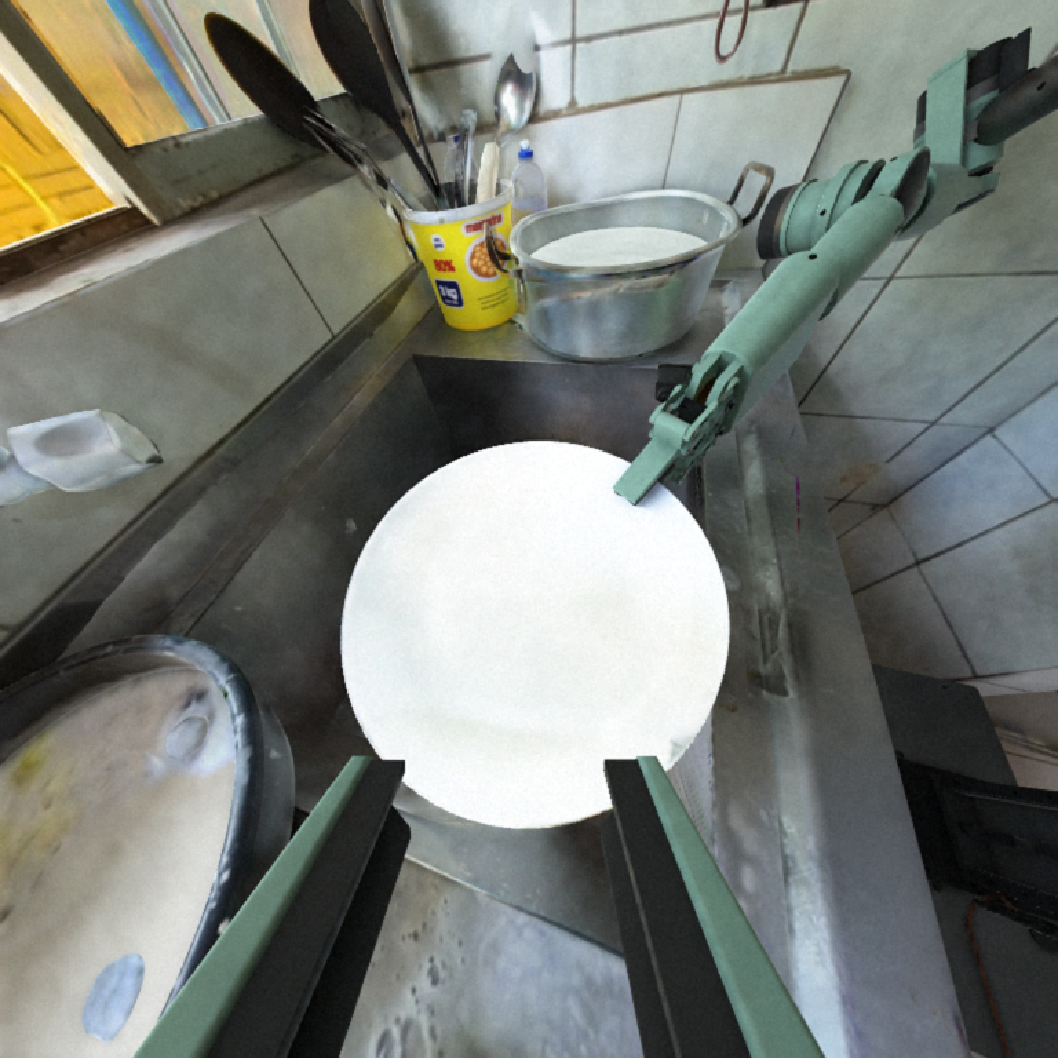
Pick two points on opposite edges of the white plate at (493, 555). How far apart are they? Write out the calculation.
True size: about 26.1 cm
Opposite edges: (372, 745), (695, 521)
Apparent size = sqrt((695 - 372)^2 + (745 - 521)^2) = 393 px
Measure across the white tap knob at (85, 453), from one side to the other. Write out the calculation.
True size: about 4.9 cm
Opposite edges: (76, 412), (94, 490)
Apparent size = sqrt((94 - 76)^2 + (490 - 412)^2) = 80 px
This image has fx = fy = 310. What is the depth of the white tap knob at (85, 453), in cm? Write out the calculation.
Distance = focal length * true size / apparent size = 310 * 4.9 / 80 = 19.0 cm
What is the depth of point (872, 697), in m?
0.227
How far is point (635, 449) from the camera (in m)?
0.623
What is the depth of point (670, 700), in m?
0.183
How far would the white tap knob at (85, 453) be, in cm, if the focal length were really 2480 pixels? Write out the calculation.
Distance = focal length * true size / apparent size = 2480 * 4.9 / 80 = 151.9 cm
